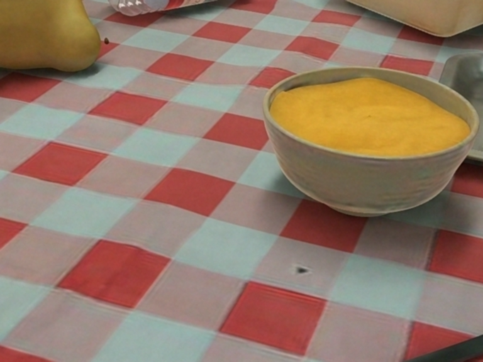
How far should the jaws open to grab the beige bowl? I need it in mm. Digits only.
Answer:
104
